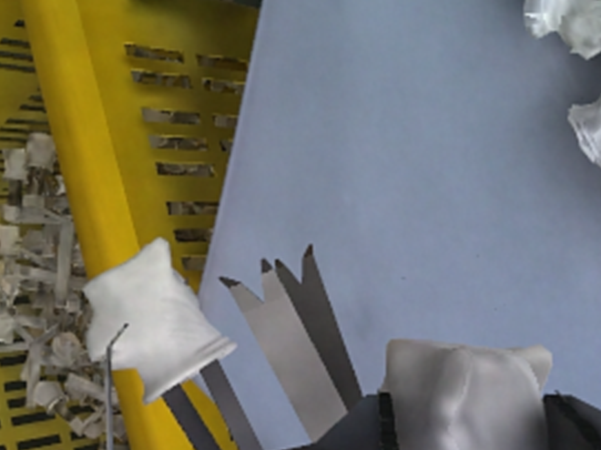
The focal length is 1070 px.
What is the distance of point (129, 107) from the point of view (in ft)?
2.267

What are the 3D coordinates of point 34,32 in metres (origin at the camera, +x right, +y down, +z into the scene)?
(-0.158, -0.114, 0.645)

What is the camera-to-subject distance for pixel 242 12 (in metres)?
0.818

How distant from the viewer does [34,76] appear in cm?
90.1

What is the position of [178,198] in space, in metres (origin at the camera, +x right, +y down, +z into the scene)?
(-0.079, -0.017, 0.692)

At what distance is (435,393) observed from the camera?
121 mm

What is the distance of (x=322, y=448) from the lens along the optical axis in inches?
4.02

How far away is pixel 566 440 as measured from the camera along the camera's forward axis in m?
0.115

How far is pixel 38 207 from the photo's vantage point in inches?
36.55

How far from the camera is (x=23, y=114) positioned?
964mm

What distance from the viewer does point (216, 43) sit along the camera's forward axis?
2.540ft
